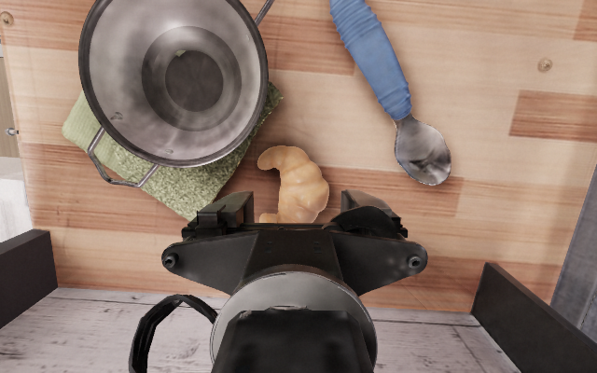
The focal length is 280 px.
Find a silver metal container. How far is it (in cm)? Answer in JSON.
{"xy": [118, 48], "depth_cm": 15.7}
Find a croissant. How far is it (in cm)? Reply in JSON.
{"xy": [304, 192], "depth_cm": 17.6}
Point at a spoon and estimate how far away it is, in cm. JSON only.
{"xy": [366, 32], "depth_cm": 16.0}
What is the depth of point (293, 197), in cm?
17.8
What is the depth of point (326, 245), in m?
0.093
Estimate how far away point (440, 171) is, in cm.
18.8
